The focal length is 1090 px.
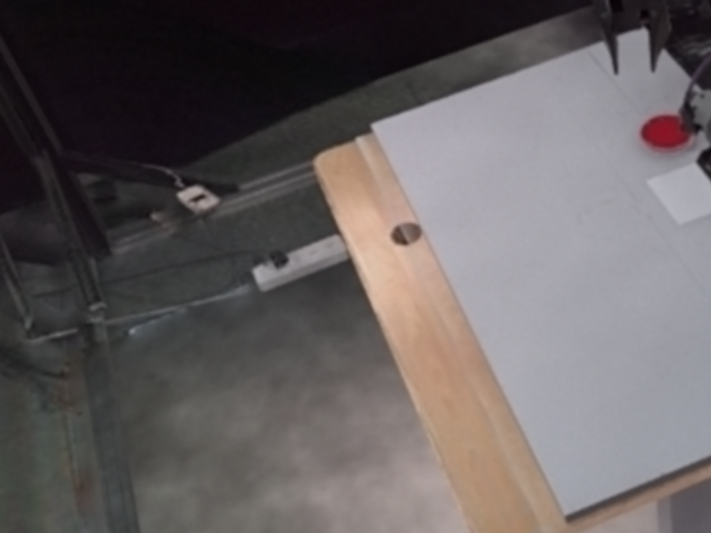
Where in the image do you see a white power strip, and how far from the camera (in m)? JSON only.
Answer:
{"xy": [304, 265], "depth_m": 2.424}

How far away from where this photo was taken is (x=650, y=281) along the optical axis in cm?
144.4

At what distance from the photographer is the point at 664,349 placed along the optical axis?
1364mm

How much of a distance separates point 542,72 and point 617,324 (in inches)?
22.14

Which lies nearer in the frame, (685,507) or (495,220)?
(685,507)

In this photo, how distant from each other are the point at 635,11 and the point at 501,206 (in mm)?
352

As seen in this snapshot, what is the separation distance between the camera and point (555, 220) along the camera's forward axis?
5.125ft

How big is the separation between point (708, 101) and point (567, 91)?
0.478 meters

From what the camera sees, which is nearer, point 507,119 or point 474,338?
point 474,338

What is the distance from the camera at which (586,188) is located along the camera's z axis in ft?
5.219

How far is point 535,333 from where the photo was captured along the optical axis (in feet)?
4.692

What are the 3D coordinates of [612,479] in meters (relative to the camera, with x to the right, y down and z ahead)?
(0.298, 0.248, 1.258)

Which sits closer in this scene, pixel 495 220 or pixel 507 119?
pixel 495 220

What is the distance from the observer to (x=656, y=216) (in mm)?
1521

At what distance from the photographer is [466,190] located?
1647 millimetres

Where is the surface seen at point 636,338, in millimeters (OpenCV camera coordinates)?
(361, 93, 1386)

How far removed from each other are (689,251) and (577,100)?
379 mm

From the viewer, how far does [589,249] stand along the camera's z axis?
1.508 m
